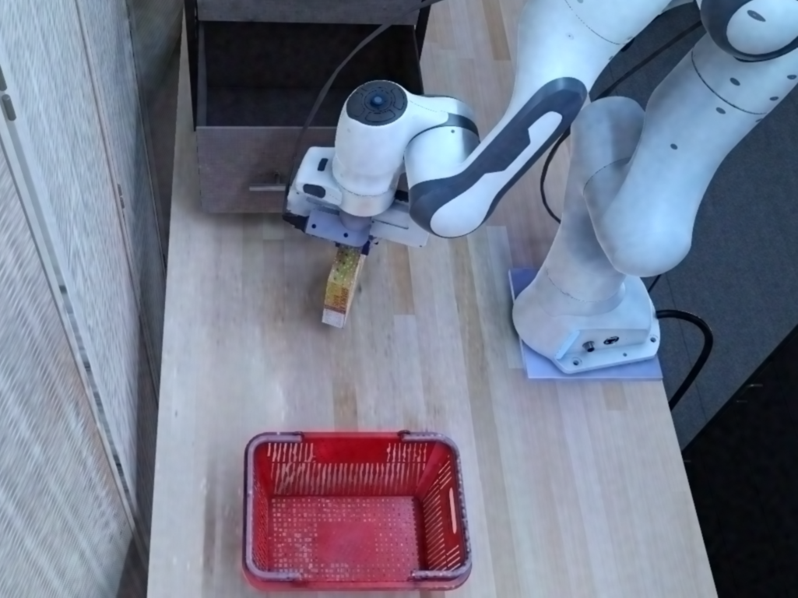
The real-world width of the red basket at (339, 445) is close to 0.9ft.
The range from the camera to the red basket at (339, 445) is 4.1ft.
